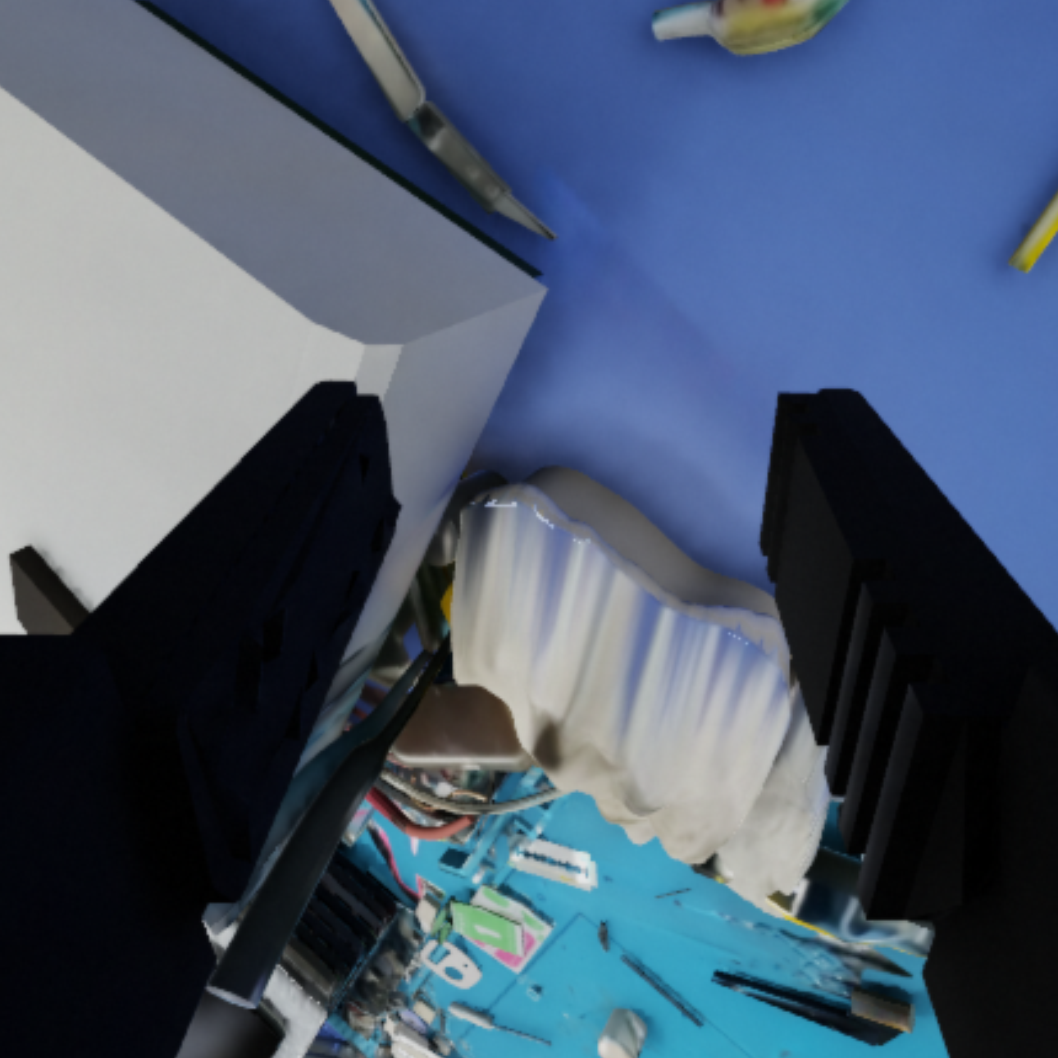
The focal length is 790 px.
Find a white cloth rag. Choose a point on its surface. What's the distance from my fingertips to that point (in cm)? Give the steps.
Where the fingertips would meet: pixel (586, 466), depth: about 7.3 cm
White cloth rag: pixel (544, 567), depth: about 23.9 cm
Forward = object depth - fingertip depth = 23.9 - 7.3 = 16.6 cm
Right of the fingertips: about -1.5 cm
Down from the fingertips: about 3.7 cm
Total distance = sqrt(forward^2 + right^2 + down^2) = sqrt(16.6^2 + (-1.5)^2 + 3.7^2) = 17.1 cm
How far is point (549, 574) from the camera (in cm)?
23.8
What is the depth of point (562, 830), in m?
0.337
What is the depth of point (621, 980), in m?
0.355
